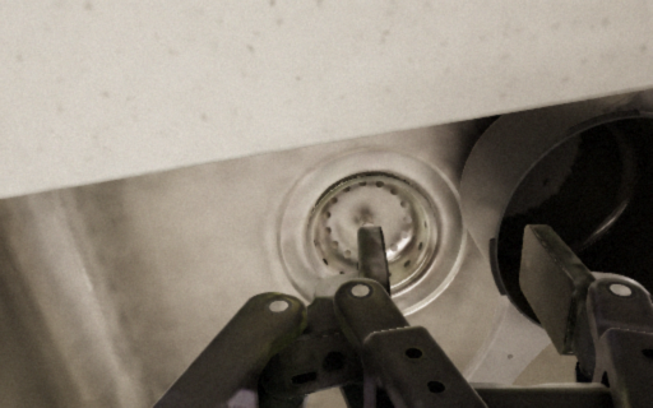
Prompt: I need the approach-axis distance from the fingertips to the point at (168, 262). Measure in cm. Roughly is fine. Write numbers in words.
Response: fourteen centimetres

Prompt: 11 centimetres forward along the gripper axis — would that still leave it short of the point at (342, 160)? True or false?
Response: true

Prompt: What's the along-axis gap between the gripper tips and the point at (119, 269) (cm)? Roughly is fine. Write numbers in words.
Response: thirteen centimetres

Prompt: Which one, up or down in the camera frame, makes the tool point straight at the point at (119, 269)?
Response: down

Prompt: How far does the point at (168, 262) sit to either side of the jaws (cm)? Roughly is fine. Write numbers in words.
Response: left fourteen centimetres

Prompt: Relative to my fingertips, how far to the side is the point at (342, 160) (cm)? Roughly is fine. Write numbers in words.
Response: left three centimetres

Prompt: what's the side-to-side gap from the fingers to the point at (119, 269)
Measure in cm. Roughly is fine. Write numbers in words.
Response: left seventeen centimetres

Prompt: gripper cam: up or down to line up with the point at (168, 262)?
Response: down

